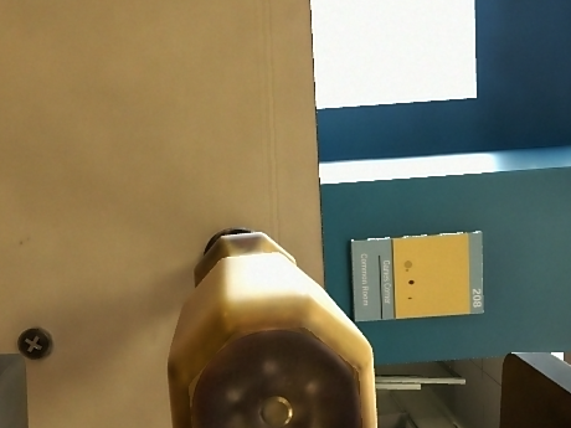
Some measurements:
Q: From this vantage point, how far off is point 178,134? (Unit: m)
A: 0.277m.
Q: From this vantage point, how far off is point 68,329? (Unit: m)
A: 0.278m.
Q: From this vantage point, how far off is point 150,142? (Unit: m)
A: 0.276m.
